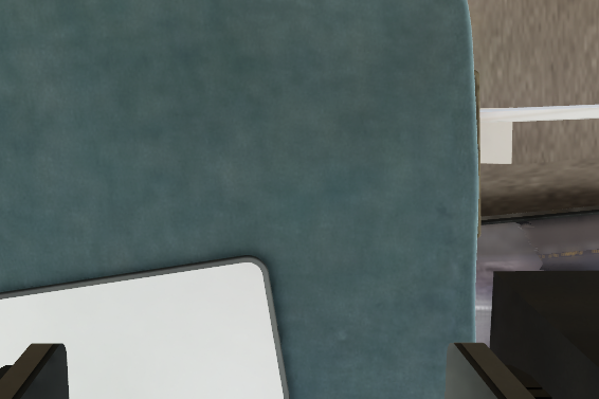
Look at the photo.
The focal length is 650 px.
Prompt: State whether the spot at pixel (378,325) appears left or right of the gripper.
Response: right

Prompt: What is the remaining forward travel for the fingers to reach the spot at pixel (221,49)?
Response: 305 mm

Prompt: If the hand keeps moving straight where it points, how far until the fingertips are level with the spot at pixel (378,325)?
Response: 309 mm

Prompt: For the spot at pixel (221,49), give the up-or-down offset from the gripper's boresight in the wrist image.
Response: up: 91 mm

Prompt: The spot at pixel (221,49) is on the left or the right of the end effector?
Response: left

